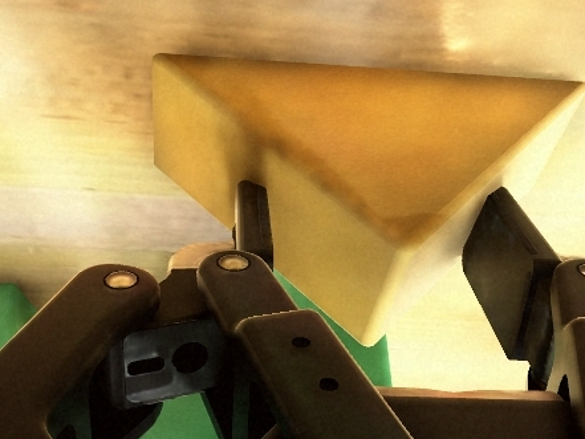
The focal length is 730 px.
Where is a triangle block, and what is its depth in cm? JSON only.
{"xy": [389, 196], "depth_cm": 13.8}
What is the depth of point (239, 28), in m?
0.154
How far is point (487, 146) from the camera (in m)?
0.149
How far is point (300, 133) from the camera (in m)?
0.147
